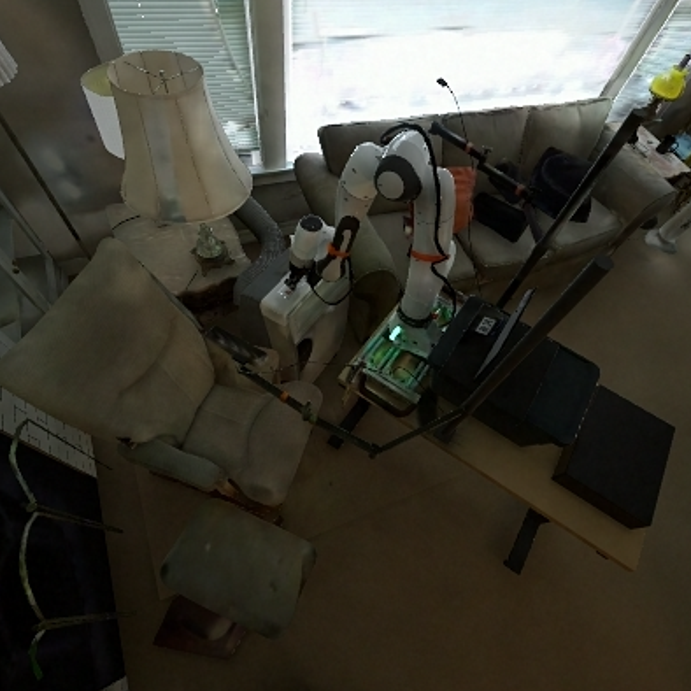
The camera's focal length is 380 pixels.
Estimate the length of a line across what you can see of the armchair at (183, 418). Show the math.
Actual span ≈ 101.1 cm
Endpoints: (52, 306), (282, 503)
Span in pixels = √((282 − 52)² + (503 − 306)²) = 303 px
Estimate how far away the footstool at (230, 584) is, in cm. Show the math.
Actual span ≈ 50.4 cm
Endpoints: (161, 564), (296, 604)
Span in pixels = √((296 − 161)² + (604 − 564)²) = 141 px
Distance from the camera = focal length × actual span / span in pixels = 380 × 50.4 / 141 = 135.8 cm
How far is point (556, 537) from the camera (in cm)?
205.4
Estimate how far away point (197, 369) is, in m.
1.619
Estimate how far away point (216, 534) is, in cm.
141.6
